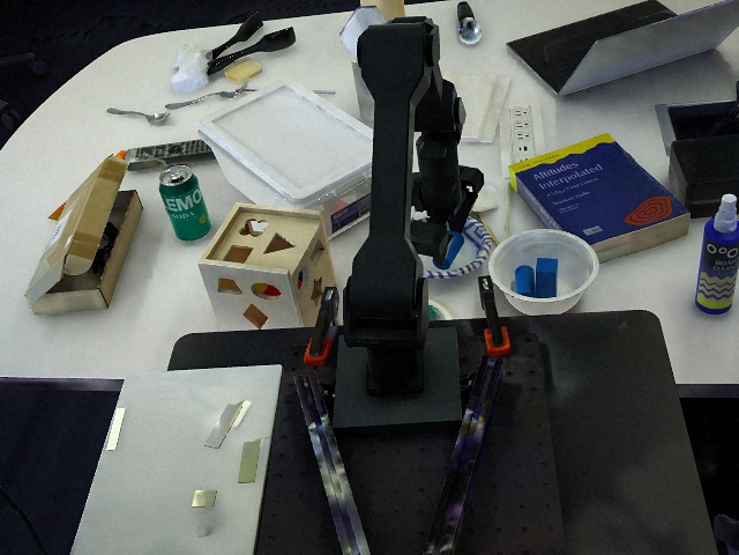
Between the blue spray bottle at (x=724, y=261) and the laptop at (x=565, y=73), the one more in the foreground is the blue spray bottle.
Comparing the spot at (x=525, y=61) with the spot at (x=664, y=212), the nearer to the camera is the spot at (x=664, y=212).
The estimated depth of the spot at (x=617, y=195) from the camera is 1.44 metres.
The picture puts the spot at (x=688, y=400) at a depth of 1.35 metres.
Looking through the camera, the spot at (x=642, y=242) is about 1.39 metres away.
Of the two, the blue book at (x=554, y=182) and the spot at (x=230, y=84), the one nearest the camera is the blue book at (x=554, y=182).
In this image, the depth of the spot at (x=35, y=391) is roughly 2.42 metres.
